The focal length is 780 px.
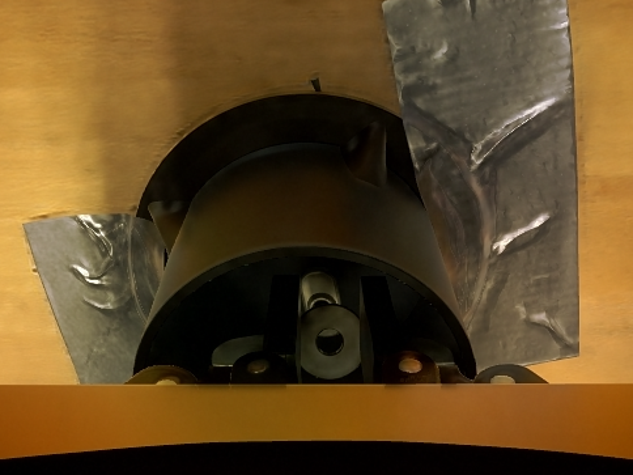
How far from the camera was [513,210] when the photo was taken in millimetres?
232

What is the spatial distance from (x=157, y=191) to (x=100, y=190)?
0.060 feet

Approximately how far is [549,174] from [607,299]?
4.9 cm

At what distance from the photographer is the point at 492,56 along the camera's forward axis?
0.694ft

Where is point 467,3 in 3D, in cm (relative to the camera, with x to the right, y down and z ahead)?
(4.0, -6.2, 20.5)

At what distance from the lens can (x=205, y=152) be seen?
21.9 centimetres

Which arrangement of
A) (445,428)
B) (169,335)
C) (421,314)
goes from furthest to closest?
(421,314) > (169,335) > (445,428)

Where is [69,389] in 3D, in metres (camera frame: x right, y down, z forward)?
(-0.007, 0.004, 0.022)

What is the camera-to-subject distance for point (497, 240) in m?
0.236

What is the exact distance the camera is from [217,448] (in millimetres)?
23

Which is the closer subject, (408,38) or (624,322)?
(408,38)

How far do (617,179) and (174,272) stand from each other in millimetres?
133

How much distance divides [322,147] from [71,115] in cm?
7.2

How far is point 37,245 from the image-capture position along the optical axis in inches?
9.33

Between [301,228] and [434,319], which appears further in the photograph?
[434,319]

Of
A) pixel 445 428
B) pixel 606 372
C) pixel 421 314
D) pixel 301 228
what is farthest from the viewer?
pixel 606 372

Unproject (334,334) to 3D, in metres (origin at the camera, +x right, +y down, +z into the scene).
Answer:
(0.006, 0.030, 0.243)

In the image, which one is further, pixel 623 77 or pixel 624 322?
pixel 624 322

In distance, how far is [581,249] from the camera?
23.8cm

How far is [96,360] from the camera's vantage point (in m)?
0.256

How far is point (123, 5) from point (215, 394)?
0.202m

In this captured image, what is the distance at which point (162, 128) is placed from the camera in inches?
8.69

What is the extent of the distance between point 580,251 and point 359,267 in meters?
0.068
